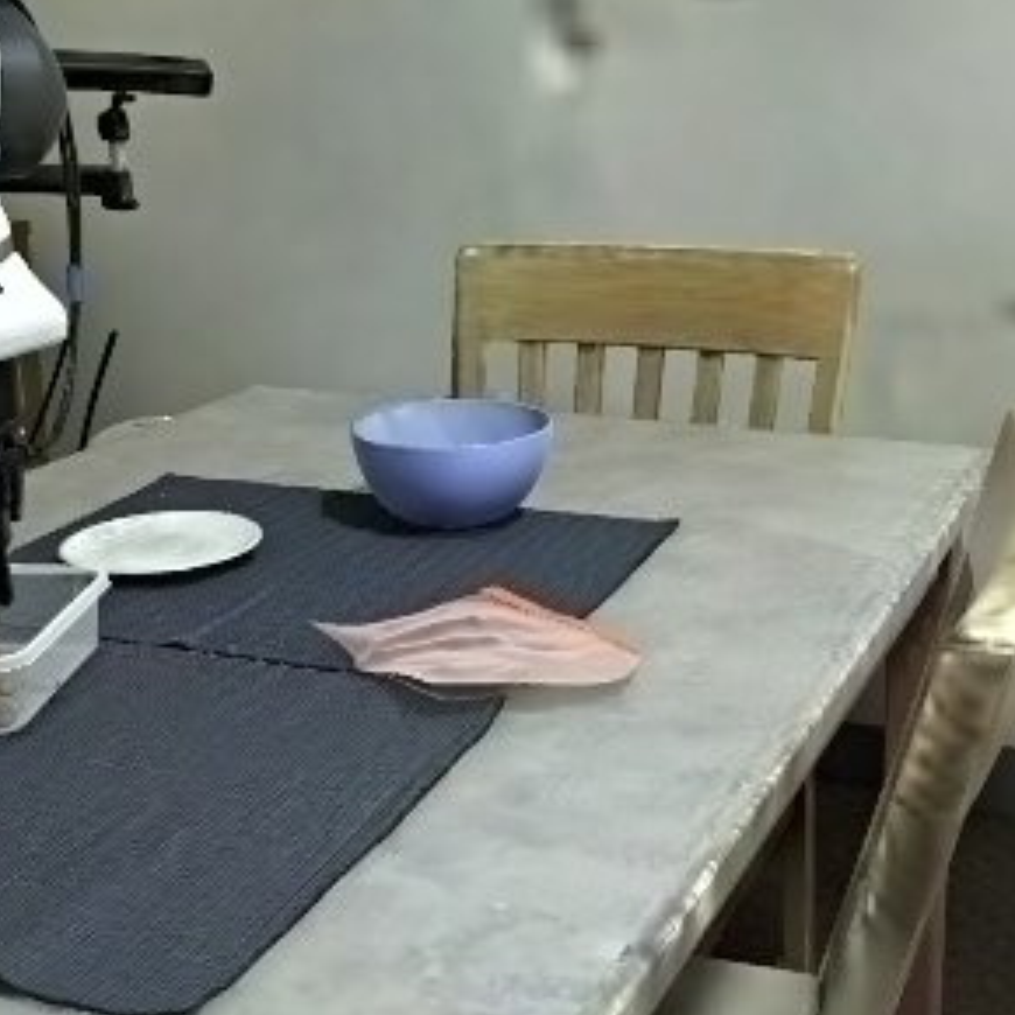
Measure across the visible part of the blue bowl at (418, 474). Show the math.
True size ~ 13.6 cm
Edge pixels: (357, 463), (546, 463)
Size in pixels = 546 - 357 = 189 px
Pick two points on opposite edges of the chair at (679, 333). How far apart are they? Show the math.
True size ~ 41.3 cm
Edge pixels: (455, 319), (853, 344)
Size in pixels = sqrt((853 - 455)**2 + (344 - 319)**2) = 399 px
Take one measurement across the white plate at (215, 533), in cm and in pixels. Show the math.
True size ~ 13.9 cm
Edge pixels: (60, 556), (262, 530)
Size in pixels = sqrt((262 - 60)**2 + (556 - 530)**2) = 204 px
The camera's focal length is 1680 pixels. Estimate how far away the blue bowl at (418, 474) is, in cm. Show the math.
Depth = focal length * true size / size in pixels = 1680 * 13.6 / 189 = 120.9 cm
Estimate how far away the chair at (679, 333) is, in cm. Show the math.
Depth = focal length * true size / size in pixels = 1680 * 41.3 / 399 = 173.9 cm
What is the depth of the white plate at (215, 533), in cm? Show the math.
Depth = focal length * true size / size in pixels = 1680 * 13.9 / 204 = 114.5 cm
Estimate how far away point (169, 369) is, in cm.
282.8
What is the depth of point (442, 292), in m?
2.572
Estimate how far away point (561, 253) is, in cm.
170.1
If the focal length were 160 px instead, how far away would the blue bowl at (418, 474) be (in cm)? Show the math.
Depth = focal length * true size / size in pixels = 160 * 13.6 / 189 = 11.5 cm
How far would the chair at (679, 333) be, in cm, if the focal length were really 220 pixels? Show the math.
Depth = focal length * true size / size in pixels = 220 * 41.3 / 399 = 22.8 cm
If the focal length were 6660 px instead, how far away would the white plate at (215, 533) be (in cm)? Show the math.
Depth = focal length * true size / size in pixels = 6660 * 13.9 / 204 = 453.8 cm
